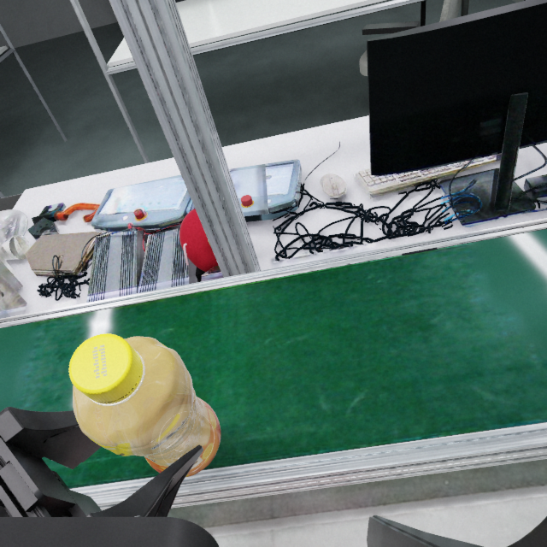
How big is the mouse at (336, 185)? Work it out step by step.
Actual size: about 7.3 cm
Opposite edges: (320, 185), (346, 185)
Size in pixels = 346 - 320 = 26 px
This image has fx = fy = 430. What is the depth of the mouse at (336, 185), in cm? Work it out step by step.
Depth = focal length * actual size / size in pixels = 430 * 7.3 / 26 = 120.7 cm
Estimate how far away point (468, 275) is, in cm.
54.5
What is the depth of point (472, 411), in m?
0.425
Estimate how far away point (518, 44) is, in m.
0.813
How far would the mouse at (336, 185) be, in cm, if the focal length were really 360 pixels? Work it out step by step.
Depth = focal length * actual size / size in pixels = 360 * 7.3 / 26 = 101.1 cm
